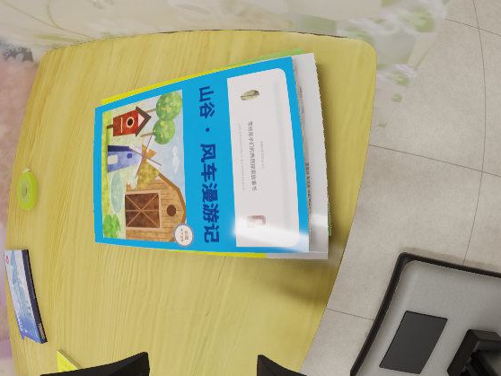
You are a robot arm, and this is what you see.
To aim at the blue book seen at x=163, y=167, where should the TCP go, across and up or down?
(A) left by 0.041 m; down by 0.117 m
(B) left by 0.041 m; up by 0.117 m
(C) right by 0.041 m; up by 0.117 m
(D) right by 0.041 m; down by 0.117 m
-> (B)
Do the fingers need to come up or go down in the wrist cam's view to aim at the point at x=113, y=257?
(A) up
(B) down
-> (A)
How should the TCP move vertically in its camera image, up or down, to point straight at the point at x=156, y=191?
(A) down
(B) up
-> (B)
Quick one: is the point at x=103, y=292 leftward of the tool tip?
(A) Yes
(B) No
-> (A)
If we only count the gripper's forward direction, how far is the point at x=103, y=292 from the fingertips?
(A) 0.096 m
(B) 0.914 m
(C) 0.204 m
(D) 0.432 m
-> (C)
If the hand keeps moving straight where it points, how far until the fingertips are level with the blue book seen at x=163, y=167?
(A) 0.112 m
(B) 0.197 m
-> (A)
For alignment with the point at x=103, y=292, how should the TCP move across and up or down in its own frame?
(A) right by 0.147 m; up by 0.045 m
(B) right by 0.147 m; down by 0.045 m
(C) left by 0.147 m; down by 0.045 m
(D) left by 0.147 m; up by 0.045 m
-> (C)
